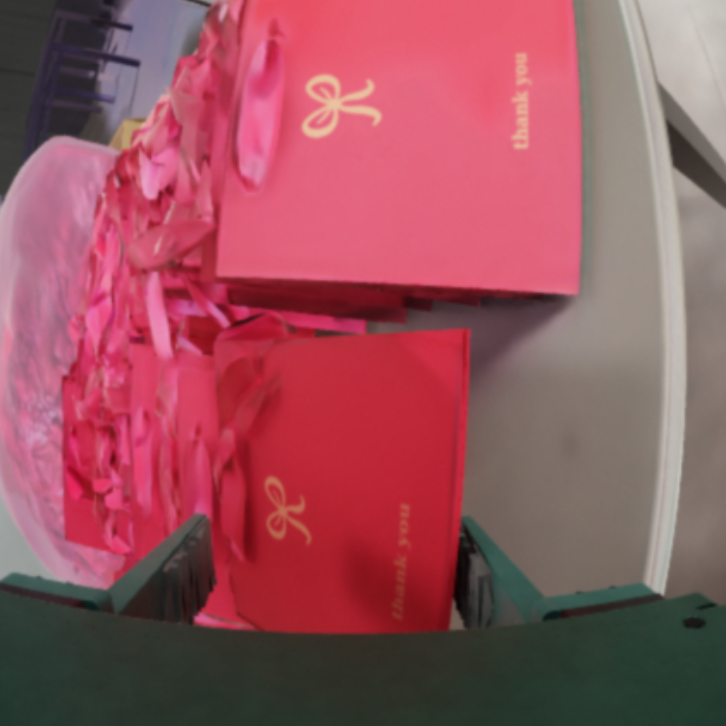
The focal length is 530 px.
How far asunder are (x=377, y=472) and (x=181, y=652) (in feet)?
0.33

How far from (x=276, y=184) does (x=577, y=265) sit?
11.7cm

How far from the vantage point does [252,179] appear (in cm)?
19.6

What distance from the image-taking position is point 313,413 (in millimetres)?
190

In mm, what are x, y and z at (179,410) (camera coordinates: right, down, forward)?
(-95, 25, 261)

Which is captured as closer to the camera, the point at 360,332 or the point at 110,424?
the point at 360,332

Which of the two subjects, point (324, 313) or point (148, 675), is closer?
point (148, 675)

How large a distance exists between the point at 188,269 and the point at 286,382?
8.5cm

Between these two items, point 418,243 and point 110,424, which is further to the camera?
point 110,424

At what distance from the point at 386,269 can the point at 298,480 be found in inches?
3.42

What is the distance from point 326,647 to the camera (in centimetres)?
7.4

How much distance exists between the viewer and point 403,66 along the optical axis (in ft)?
0.58

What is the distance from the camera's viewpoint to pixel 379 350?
6.40 inches

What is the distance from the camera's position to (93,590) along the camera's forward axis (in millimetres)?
91

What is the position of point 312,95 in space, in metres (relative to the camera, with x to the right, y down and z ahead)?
(-0.020, -0.106, 0.189)

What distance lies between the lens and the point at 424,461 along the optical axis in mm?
146

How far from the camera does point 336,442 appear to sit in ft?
0.59
